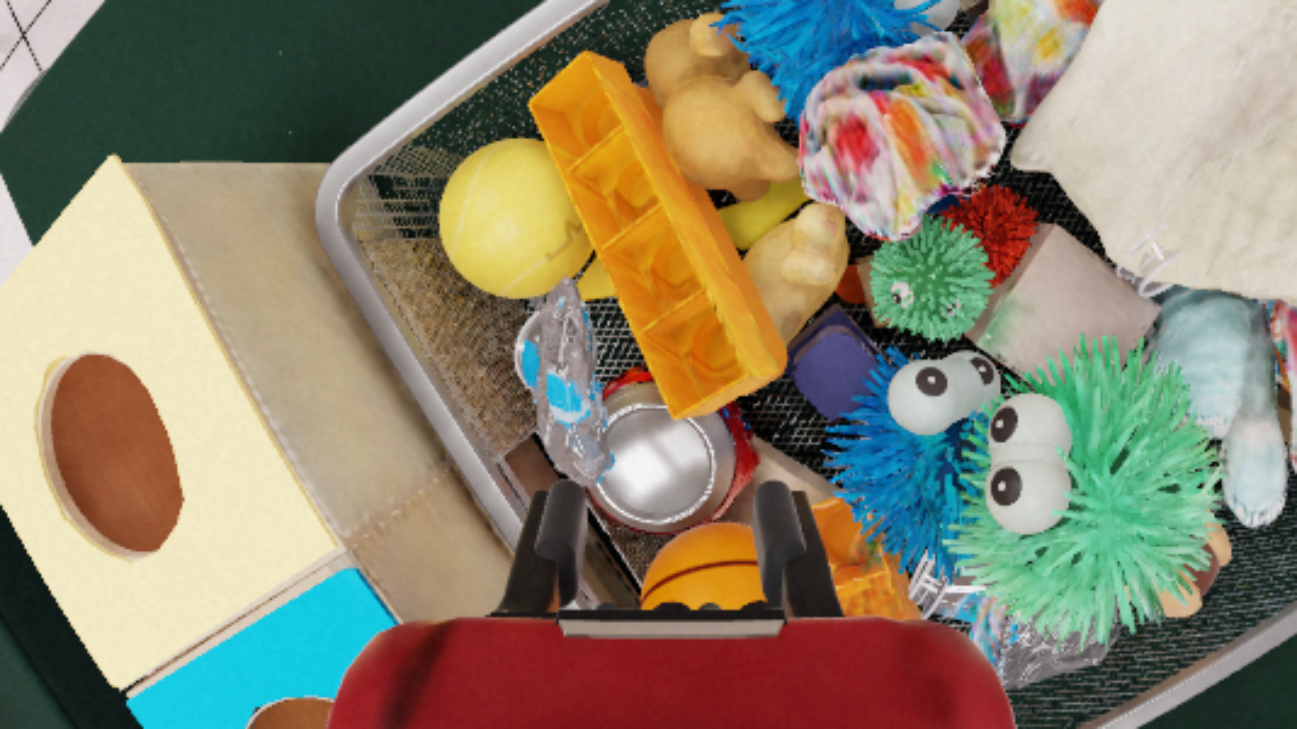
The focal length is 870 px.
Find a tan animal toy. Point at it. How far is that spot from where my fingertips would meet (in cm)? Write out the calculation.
Where the fingertips would meet: at (670, 504), depth ~ 21.6 cm
Tan animal toy: at (734, 139), depth ~ 27.2 cm
Ahead = object depth - fingertip depth = 27.2 - 21.6 = 5.6 cm
Right of the fingertips ~ 2.1 cm
Down from the fingertips ~ -11.0 cm
Straight-line distance = sqrt(ahead**2 + right**2 + down**2) = sqrt(5.6**2 + 2.1**2 + (-11.0)**2) = 12.5 cm
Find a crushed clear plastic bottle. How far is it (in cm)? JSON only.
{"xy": [559, 397], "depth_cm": 27.0}
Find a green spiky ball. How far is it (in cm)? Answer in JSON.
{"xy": [1128, 511], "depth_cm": 22.3}
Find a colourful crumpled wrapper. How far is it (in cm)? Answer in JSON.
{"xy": [863, 130], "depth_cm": 24.2}
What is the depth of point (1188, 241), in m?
0.239
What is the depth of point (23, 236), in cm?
122.2
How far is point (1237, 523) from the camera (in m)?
0.326
